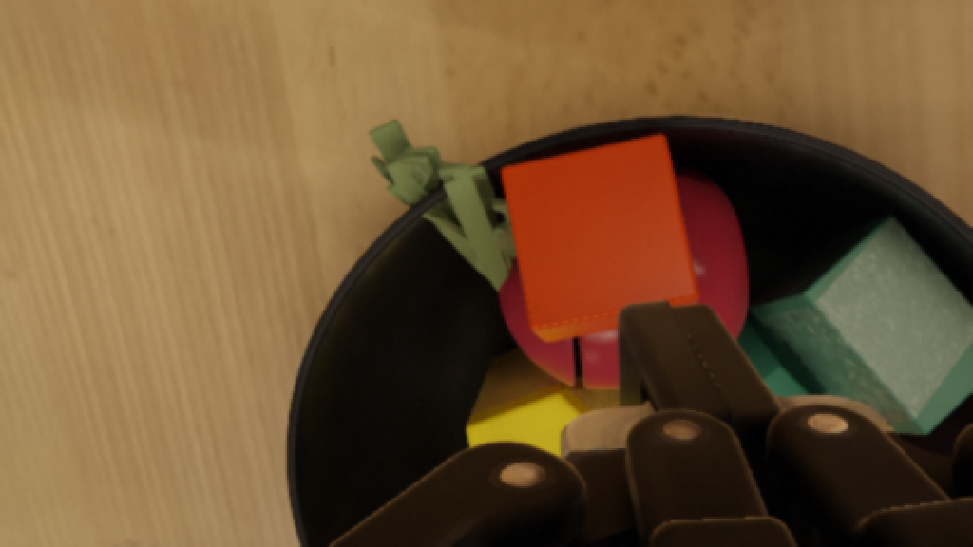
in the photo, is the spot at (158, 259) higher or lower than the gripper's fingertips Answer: The spot at (158, 259) is higher in the photo.
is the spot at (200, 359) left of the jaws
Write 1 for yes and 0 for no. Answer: 1
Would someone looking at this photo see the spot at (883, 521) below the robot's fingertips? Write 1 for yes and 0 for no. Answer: 1.
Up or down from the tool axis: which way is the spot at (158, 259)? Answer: Move down.
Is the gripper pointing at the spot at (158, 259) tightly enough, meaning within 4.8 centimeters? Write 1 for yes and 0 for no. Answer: 0
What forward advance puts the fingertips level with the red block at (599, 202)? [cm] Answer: 6 centimeters in the pointing direction.
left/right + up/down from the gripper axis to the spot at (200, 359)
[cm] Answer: Move the gripper 10 centimeters to the left and 6 centimeters down.
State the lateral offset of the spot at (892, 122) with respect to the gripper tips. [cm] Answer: Something like 8 centimeters to the right.
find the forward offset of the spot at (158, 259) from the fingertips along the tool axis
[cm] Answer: About 15 centimeters along the axis.
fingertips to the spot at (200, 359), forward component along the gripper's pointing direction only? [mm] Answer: About 150 millimeters, forward only.
